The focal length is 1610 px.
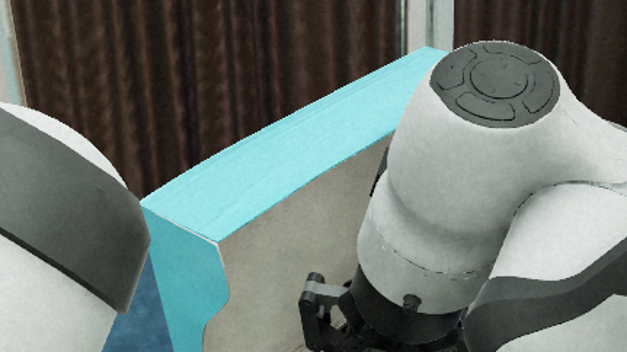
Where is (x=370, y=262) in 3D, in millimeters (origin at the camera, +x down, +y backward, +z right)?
(54, -1001, 35)

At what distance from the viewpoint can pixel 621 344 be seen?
2.734ft

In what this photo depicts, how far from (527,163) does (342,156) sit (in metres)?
0.256

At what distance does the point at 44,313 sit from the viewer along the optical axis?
525 mm

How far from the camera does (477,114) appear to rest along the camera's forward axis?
87.8 cm

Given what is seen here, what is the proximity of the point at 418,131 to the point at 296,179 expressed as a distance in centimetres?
22.5

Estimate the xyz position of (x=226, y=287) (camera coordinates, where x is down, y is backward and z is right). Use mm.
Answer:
(76, -1103, -60)

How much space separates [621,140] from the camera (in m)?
0.917

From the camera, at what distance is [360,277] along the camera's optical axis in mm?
1039

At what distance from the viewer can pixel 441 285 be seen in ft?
3.210

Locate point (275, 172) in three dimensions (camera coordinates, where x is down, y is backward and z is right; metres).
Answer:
(-0.003, -1.132, -0.027)

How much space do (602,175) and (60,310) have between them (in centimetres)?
44.7

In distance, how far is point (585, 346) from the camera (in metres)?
0.839

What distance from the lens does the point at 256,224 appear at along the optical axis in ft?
4.009

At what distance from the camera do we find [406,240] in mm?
961
